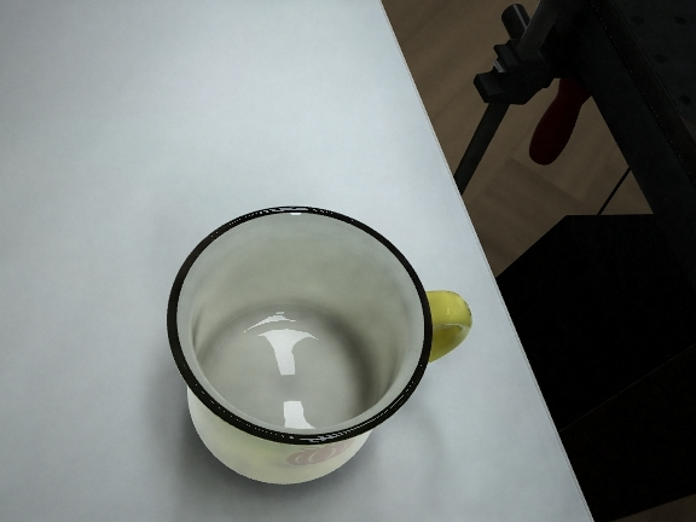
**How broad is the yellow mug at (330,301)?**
Close to 95 millimeters.

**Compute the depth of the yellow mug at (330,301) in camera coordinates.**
Estimated at 311 millimeters.

